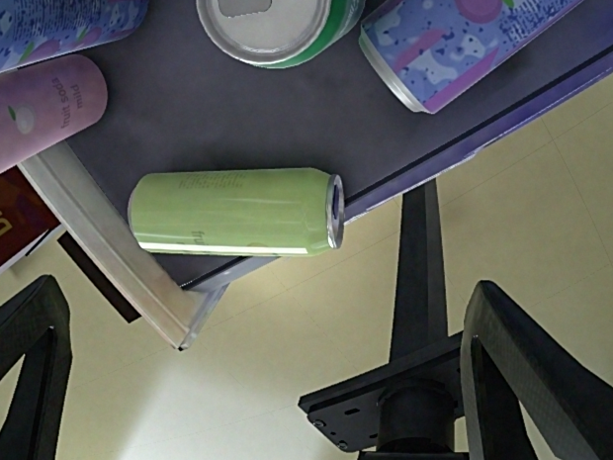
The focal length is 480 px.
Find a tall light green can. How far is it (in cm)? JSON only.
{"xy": [255, 220], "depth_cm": 29.1}
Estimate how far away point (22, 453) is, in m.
0.080
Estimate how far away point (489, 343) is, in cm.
8.7
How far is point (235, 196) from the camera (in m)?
0.297
